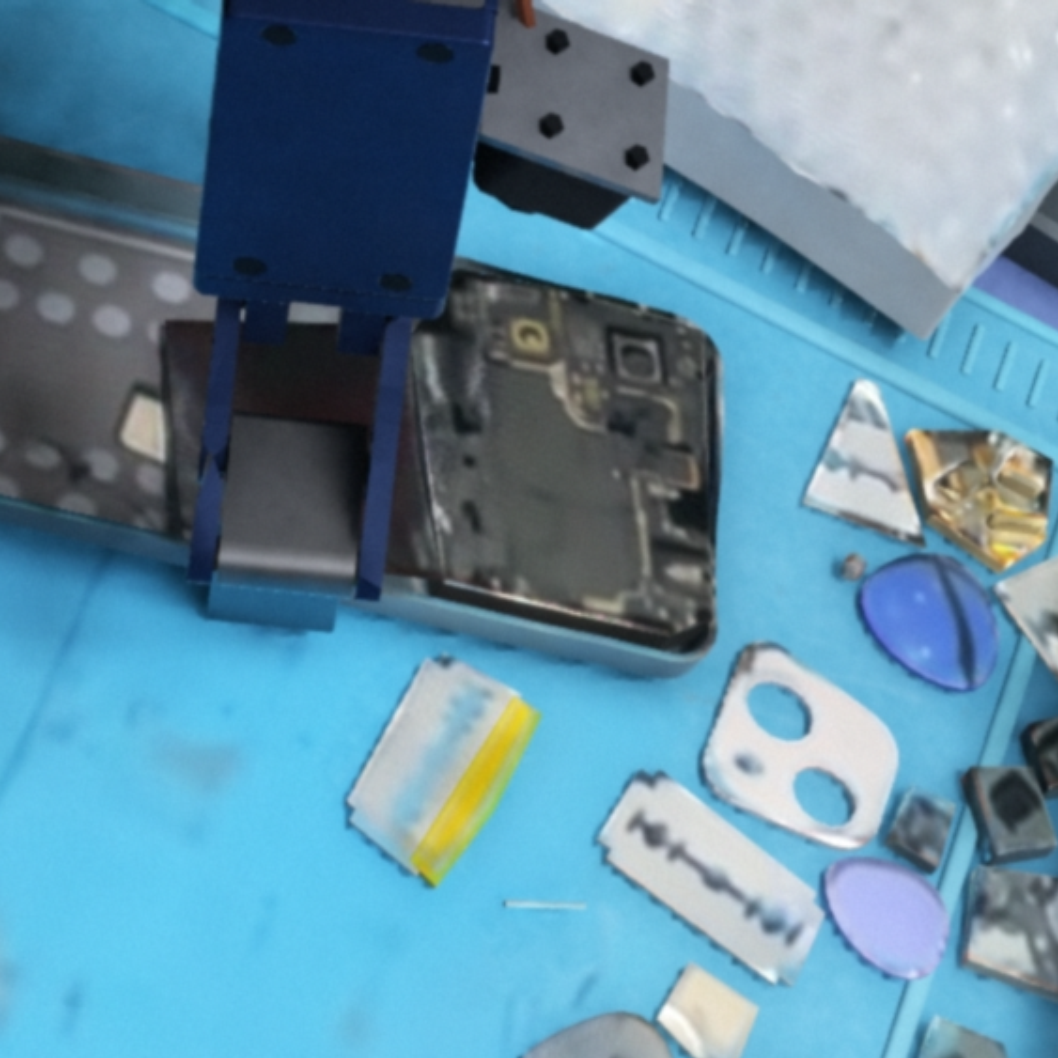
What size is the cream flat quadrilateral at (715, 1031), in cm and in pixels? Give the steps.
True size ≈ 1.5 cm
Edge pixels: (667, 999), (742, 1049)
Size in the image = √((742 - 667)² + (1049 - 999)²) = 90 px
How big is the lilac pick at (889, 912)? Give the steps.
True size ≈ 2.5 cm
Edge pixels: (837, 860), (939, 962)
Size in the image = √((939 - 837)² + (962 - 860)²) = 144 px
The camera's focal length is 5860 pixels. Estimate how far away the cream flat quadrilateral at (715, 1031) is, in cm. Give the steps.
Depth = focal length × true size / size in the image = 5860 × 1.5 / 90 = 97.7 cm
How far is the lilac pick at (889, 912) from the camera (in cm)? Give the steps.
Depth = focal length × true size / size in the image = 5860 × 2.5 / 144 = 101.7 cm
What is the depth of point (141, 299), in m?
1.037
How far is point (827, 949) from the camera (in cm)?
102.0
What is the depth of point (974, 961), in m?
1.026
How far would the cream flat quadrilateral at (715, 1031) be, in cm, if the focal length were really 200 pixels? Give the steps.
Depth = focal length × true size / size in the image = 200 × 1.5 / 90 = 3.3 cm
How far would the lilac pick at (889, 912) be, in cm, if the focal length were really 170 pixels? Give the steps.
Depth = focal length × true size / size in the image = 170 × 2.5 / 144 = 3.0 cm
